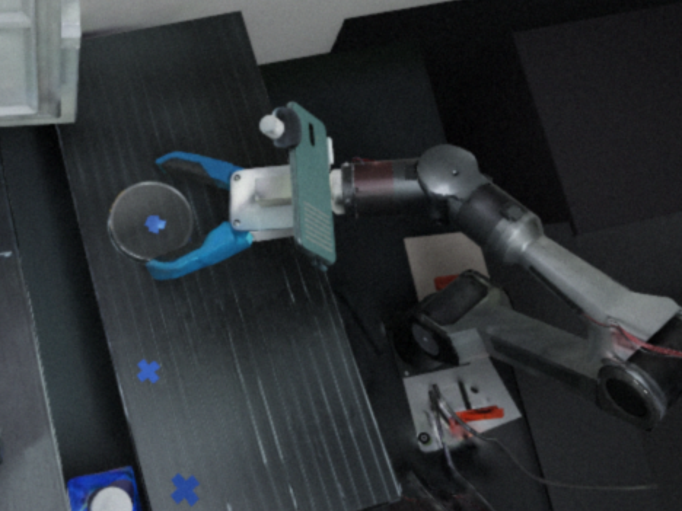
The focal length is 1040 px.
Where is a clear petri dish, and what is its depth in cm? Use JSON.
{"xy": [134, 214], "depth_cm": 114.1}
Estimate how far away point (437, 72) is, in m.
1.610
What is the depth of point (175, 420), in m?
1.058
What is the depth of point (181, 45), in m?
1.258
